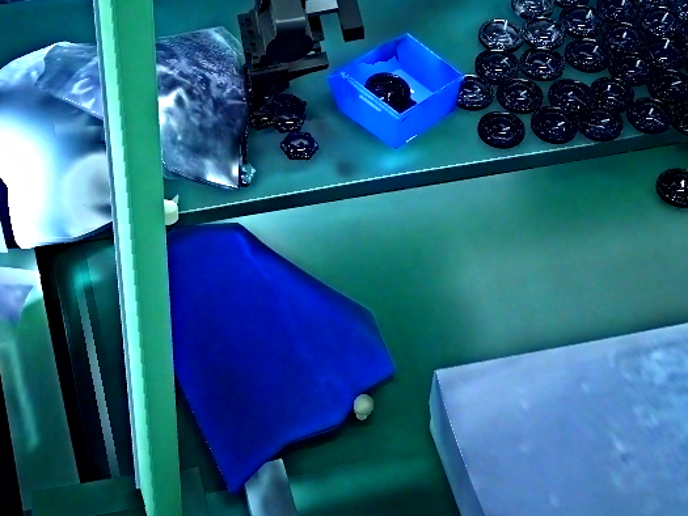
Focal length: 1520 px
> Depth reading at the surface at [277, 443]? In m, please. Round it. Number only.
1.7
> Under 0.7 m from the camera, the green frame post @ [121, 38]? Return a boolean.
False
> Which object, the blue box @ [435, 75] or the blue cloth @ [254, 387], has more distance to the camera?
blue box
> If I'm looking through this camera, how far away is the surface at [271, 224]? In m, please. Round it. Number only.
1.9
> Please tell me whether the surface at [661, 83] or the surface at [634, 345] is farther from the camera.
surface at [661, 83]
